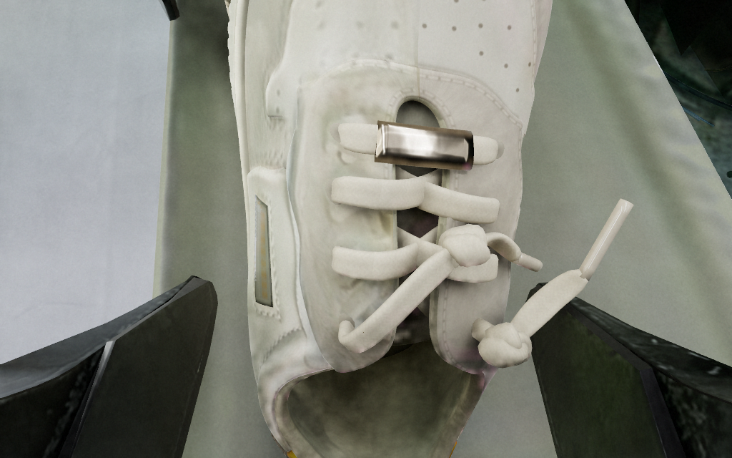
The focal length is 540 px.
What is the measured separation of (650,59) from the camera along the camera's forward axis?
0.301 meters

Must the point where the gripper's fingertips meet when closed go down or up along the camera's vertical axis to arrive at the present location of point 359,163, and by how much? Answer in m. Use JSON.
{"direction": "up", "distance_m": 0.025}

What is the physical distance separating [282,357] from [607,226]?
0.245 feet

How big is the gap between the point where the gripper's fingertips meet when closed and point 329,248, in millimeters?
39

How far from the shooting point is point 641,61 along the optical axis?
301mm

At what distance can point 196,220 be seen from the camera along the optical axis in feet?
0.713

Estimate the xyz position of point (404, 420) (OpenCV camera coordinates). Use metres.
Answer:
(0.011, 0.057, 0.161)

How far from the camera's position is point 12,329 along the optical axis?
0.373 m

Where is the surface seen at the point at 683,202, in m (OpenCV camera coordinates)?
(0.152, -0.013, 0.258)

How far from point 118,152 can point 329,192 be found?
41.2cm

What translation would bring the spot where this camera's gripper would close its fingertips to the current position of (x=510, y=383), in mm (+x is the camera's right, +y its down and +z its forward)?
(54, 46, 64)

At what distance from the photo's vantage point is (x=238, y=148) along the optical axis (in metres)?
0.242

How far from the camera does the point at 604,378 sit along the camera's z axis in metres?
0.100

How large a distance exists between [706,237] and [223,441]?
0.743 ft

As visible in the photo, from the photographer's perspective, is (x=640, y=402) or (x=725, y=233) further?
(x=725, y=233)

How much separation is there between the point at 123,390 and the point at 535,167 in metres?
0.215

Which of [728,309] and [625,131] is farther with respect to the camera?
[625,131]

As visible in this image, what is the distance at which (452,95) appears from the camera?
105 millimetres

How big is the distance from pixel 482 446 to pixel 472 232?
0.121 metres

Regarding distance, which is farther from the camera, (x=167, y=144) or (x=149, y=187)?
(x=149, y=187)

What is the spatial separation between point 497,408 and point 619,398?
4.44 inches

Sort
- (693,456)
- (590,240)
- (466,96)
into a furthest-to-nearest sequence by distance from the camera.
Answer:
(590,240), (466,96), (693,456)

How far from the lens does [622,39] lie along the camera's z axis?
1.017 ft

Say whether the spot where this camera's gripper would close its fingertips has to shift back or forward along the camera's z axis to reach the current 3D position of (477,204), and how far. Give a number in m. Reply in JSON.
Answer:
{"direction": "back", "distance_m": 0.037}

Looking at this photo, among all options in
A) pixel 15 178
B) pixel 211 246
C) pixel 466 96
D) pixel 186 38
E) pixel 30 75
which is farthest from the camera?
pixel 30 75

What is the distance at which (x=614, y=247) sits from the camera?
24.2cm

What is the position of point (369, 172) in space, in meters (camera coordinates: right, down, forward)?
(0.001, -0.011, 0.101)
